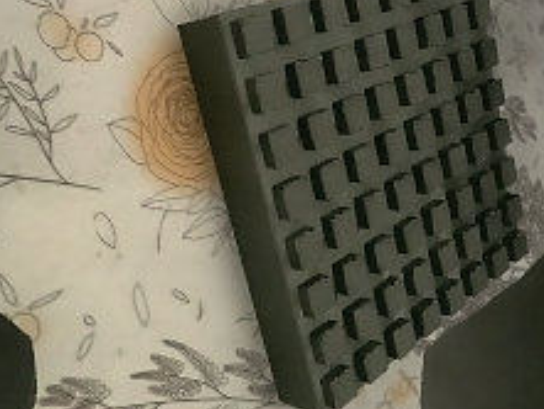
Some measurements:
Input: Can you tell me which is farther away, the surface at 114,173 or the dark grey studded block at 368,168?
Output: the dark grey studded block at 368,168
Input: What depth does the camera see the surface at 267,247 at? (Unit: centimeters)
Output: approx. 21 cm
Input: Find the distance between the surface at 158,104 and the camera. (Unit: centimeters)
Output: approx. 20 cm
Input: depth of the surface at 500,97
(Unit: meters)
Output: approx. 0.28 m
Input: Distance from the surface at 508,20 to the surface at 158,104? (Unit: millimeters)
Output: approx. 196 mm
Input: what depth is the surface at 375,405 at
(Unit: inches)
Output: approx. 11 in
